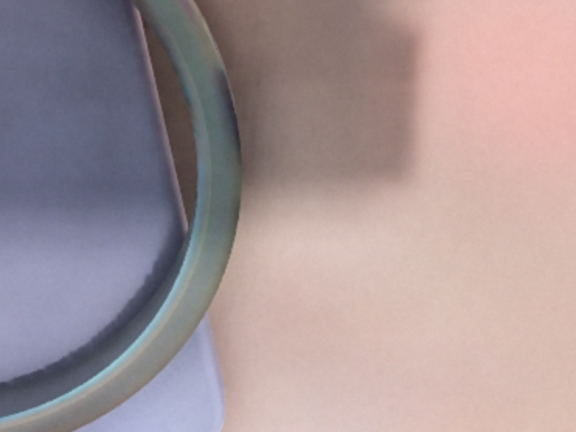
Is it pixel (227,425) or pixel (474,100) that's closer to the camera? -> Going with pixel (474,100).
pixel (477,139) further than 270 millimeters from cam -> no
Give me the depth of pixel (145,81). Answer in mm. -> 113 millimeters, roughly.
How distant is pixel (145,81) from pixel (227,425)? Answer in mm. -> They're about 66 millimeters apart.
